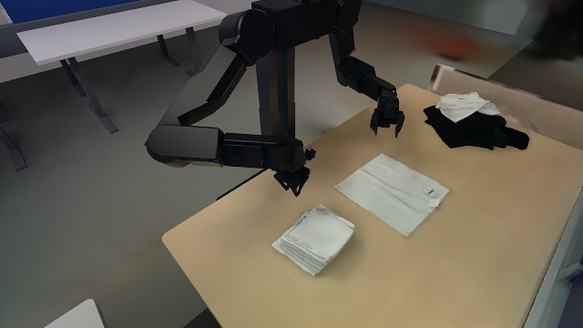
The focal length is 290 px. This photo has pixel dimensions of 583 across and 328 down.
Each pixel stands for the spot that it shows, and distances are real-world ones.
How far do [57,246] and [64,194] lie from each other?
0.459 meters

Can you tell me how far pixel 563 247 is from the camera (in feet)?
2.723

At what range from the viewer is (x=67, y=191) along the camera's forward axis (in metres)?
2.054

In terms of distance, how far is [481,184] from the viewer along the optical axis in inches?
42.68

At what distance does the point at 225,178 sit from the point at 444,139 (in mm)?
1475

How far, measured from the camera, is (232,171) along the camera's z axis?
219.6 cm

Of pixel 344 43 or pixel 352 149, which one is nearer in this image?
pixel 344 43

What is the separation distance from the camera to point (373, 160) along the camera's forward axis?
3.869 feet

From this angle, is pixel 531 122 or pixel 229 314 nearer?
pixel 229 314

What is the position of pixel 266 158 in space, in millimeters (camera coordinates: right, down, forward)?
(-64, -15, 735)

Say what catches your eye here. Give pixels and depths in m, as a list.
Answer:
- folded towel (314, 229): 0.858 m
- white garment (462, 103): 1.312 m
- white towel (403, 199): 1.029 m

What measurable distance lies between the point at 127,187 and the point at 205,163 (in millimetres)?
1688

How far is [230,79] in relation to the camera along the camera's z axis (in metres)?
0.750

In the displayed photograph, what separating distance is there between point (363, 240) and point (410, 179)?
13.69 inches

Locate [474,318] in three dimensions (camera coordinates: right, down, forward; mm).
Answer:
(471, 398, 741)

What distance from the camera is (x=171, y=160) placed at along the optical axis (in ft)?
2.275

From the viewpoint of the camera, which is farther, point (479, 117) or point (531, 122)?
point (531, 122)

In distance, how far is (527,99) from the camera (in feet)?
4.507
